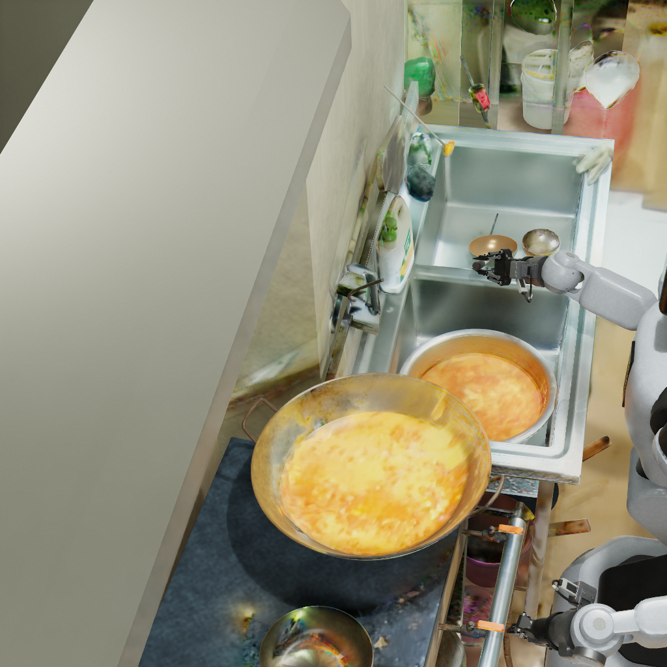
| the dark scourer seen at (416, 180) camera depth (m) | 3.60 |
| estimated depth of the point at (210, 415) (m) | 1.63 |
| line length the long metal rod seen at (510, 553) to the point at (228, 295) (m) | 1.34 |
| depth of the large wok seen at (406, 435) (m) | 2.88 |
